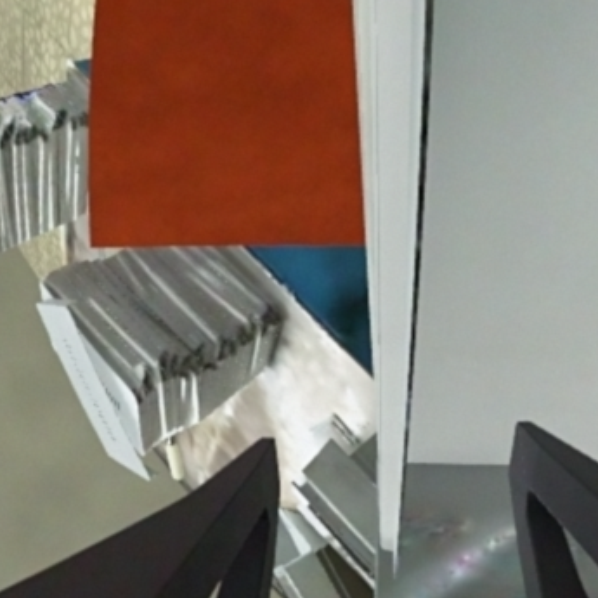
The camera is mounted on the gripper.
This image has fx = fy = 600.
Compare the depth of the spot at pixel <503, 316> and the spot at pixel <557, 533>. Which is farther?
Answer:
spot at pixel <503, 316>
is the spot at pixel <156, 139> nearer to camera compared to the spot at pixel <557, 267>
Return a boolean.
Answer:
false
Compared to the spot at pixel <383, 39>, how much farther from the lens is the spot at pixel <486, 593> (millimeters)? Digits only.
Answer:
116
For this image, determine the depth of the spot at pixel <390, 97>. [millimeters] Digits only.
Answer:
77
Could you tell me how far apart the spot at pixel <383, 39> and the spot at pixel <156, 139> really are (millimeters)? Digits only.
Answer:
179
